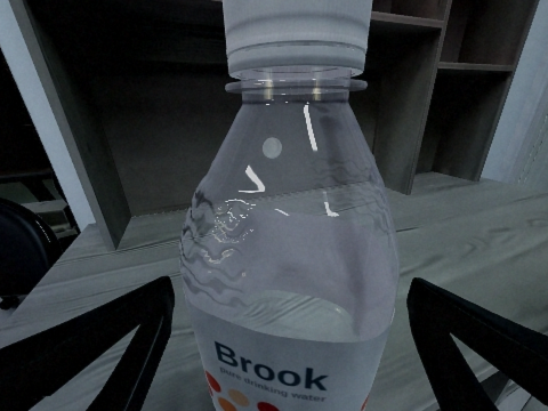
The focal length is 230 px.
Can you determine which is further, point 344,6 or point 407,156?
point 407,156

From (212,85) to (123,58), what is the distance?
142 mm

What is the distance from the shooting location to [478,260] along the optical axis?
309 millimetres

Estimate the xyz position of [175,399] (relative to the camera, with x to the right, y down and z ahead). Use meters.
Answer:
(-0.075, 0.148, 0.175)

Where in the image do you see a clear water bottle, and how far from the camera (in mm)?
(265, 312), 48 mm

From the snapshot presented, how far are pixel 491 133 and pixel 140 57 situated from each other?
2.623 feet

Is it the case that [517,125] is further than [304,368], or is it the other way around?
[517,125]

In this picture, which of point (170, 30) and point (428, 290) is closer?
point (428, 290)

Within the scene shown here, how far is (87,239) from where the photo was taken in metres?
0.401

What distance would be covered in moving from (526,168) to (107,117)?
5.188ft

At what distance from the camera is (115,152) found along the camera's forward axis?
43.3cm

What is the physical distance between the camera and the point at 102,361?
205 millimetres

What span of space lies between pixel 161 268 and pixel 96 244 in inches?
5.99

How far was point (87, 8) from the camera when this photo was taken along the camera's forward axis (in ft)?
1.015

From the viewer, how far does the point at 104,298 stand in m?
0.273

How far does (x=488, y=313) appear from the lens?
61mm

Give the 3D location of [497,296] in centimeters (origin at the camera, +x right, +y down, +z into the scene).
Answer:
(25.6, 10.4, 25.1)

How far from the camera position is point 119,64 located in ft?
1.276
